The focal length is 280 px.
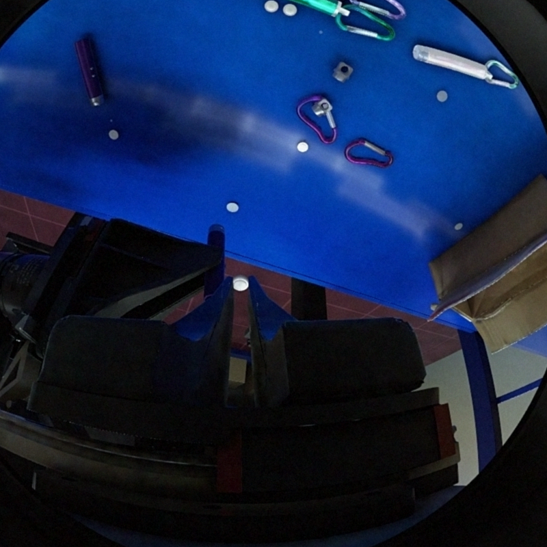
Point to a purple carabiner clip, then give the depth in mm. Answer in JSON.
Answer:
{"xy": [331, 121], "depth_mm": 196}

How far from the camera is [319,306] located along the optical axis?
0.53 m

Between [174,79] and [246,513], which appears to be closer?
[246,513]

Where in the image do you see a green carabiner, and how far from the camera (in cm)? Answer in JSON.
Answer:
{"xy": [377, 20], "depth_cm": 12.5}

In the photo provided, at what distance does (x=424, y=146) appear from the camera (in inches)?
8.19

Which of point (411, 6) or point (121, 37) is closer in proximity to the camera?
point (411, 6)

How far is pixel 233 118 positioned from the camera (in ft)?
0.66

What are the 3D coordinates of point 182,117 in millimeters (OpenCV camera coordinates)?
(-75, -131, 198)

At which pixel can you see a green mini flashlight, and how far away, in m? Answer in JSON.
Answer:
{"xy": [318, 3], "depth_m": 0.116}

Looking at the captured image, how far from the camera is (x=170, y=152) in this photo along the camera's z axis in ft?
0.74

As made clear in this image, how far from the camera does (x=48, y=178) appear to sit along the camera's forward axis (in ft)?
0.77

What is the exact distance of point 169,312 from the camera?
17.2 cm

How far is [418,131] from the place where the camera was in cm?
19.7

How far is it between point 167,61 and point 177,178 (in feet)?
0.38

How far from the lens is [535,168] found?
0.645 ft

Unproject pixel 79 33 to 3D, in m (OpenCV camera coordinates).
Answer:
(-0.150, -0.193, 0.121)

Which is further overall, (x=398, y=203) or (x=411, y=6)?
(x=398, y=203)

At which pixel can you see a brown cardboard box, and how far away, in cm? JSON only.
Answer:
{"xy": [517, 259], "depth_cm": 19.2}

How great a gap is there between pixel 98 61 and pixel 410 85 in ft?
0.82

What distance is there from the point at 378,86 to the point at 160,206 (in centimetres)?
24.3

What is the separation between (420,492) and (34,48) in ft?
1.10

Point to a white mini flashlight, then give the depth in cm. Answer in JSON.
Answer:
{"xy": [477, 72], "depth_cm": 13.3}
